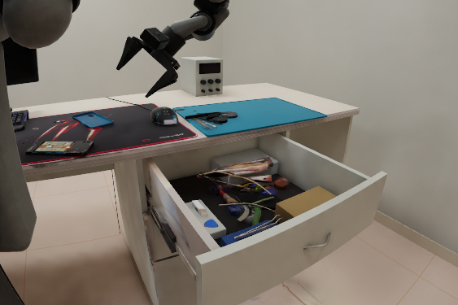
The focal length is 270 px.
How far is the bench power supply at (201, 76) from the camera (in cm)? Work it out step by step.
Real span ≈ 16.6 cm
Edge pixels: (201, 57), (201, 95)
Span in pixels = 95 - 57 = 38 px
Distance = focal length × real span / span in pixels = 270 × 16.6 / 38 = 117.9 cm
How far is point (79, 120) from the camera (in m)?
0.76
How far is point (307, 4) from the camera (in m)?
1.69
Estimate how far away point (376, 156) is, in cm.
137.6
